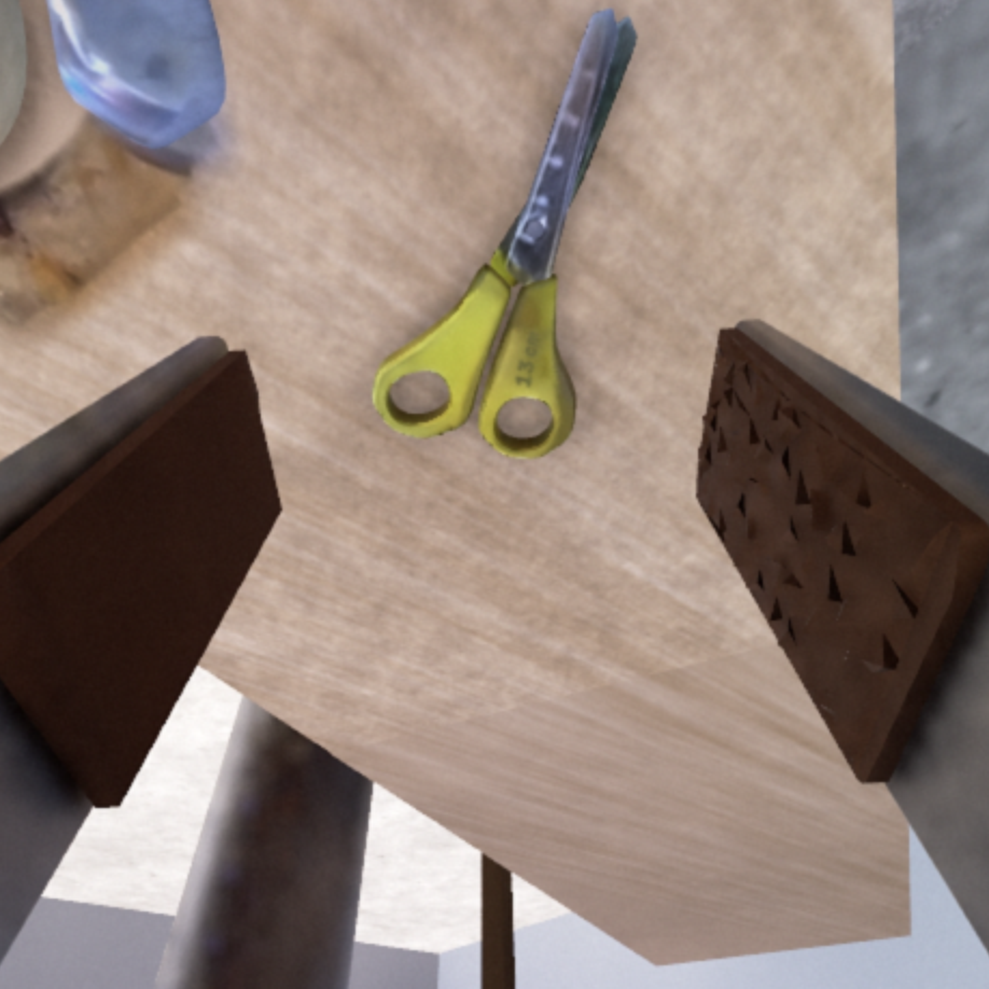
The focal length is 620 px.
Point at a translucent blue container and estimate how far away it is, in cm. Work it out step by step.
Pixel: (141, 16)
Endpoints: (56, 61), (217, 33)
Apparent span = sqrt((217 - 56)^2 + (61 - 33)^2) = 163 px
Actual span: about 3.7 cm
Distance = focal length * actual span / apparent span = 620 * 3.7 / 163 = 14.1 cm
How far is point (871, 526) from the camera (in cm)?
4.9
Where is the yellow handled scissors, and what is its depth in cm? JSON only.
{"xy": [533, 255], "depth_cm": 17.5}
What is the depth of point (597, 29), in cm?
14.0
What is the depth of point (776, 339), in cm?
7.3
